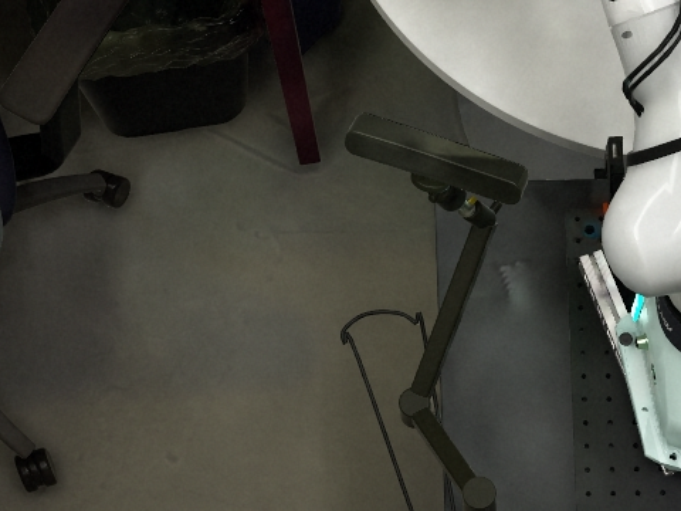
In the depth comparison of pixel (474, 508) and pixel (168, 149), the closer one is pixel (474, 508).
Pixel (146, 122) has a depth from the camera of 3.4 metres.
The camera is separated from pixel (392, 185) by 3.4 metres.
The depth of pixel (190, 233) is 3.4 metres.
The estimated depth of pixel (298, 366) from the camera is 3.3 metres.
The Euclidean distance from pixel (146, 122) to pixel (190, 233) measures 0.2 metres.
